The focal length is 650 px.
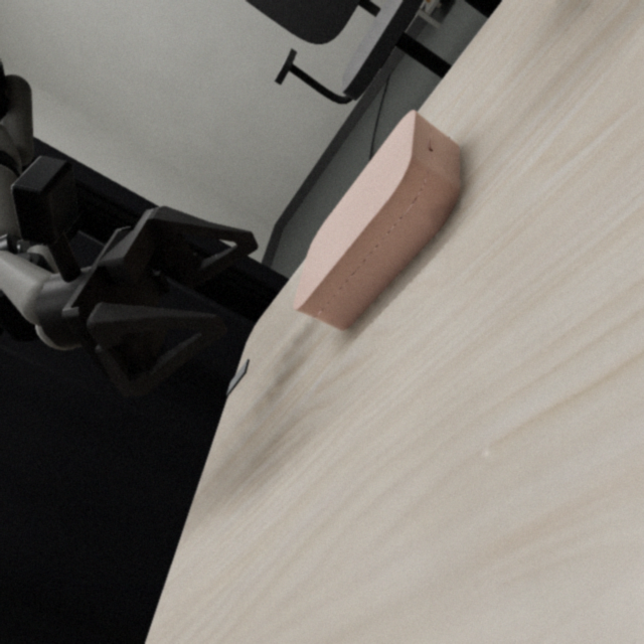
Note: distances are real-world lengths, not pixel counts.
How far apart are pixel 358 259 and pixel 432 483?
0.159 m

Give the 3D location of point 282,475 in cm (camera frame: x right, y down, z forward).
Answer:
(-2.3, 8.8, 37.3)

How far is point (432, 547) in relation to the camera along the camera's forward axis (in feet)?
0.681

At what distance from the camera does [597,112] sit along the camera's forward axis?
0.251 meters

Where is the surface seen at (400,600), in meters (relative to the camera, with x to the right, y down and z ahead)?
(0.025, 0.090, 0.209)

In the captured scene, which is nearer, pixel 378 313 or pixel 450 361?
pixel 450 361

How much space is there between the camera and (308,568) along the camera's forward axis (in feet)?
0.925

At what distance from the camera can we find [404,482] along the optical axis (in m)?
0.244

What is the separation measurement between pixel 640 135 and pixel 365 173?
0.204 m

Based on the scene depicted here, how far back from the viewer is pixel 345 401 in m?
0.340

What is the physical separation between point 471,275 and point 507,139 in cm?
8.4

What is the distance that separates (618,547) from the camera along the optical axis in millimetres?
145

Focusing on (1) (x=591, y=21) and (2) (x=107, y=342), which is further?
(2) (x=107, y=342)

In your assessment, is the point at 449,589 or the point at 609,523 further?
the point at 449,589

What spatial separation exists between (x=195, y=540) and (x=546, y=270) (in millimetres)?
349

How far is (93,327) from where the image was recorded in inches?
15.49

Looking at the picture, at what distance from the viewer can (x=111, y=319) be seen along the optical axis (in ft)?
1.296
